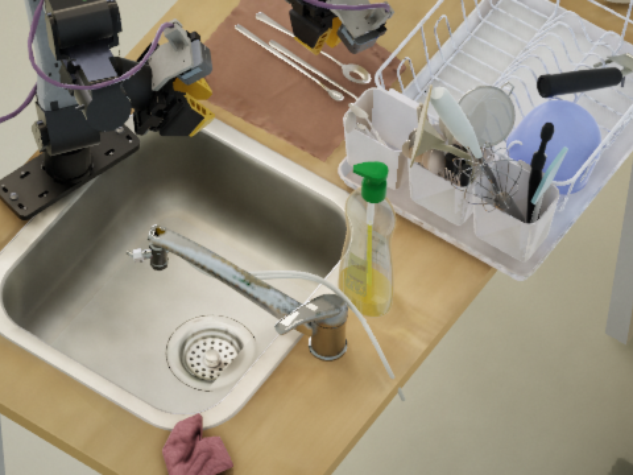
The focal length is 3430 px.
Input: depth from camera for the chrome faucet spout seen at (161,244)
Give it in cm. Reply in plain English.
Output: The camera sees the chrome faucet spout seen at (161,244) at a depth of 431 cm.
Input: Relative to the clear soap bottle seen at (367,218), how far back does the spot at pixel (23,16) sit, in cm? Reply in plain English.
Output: Behind the clear soap bottle seen at (367,218), at a greater camera distance, sits the spot at pixel (23,16), by 162 cm.
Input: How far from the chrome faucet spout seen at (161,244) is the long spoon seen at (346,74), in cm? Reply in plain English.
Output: The distance of the long spoon seen at (346,74) from the chrome faucet spout seen at (161,244) is about 48 cm.
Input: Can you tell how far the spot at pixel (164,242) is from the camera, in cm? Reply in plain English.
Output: The camera depth at the spot at pixel (164,242) is 430 cm.
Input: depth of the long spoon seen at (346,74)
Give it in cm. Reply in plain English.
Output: The long spoon seen at (346,74) sits 466 cm from the camera.
